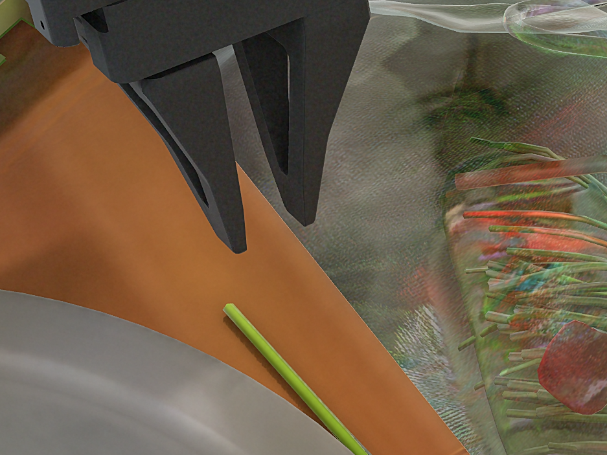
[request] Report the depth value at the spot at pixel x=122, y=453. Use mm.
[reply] 675mm
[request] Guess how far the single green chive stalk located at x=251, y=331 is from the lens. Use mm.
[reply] 778mm
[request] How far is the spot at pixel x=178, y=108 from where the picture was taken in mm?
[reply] 641mm
